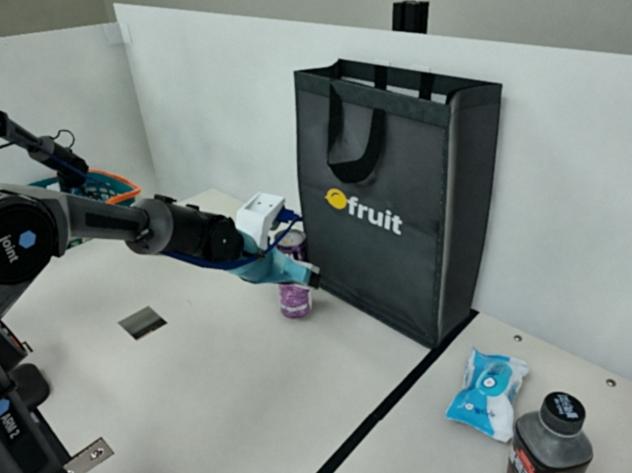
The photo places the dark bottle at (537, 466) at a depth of 47 cm.
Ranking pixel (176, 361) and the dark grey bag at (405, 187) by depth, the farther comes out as pixel (176, 361).
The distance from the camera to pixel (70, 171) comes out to 107 cm.
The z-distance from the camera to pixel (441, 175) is 59 cm.
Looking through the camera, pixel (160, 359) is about 76 cm away.
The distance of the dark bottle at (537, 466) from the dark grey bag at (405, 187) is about 36 cm.
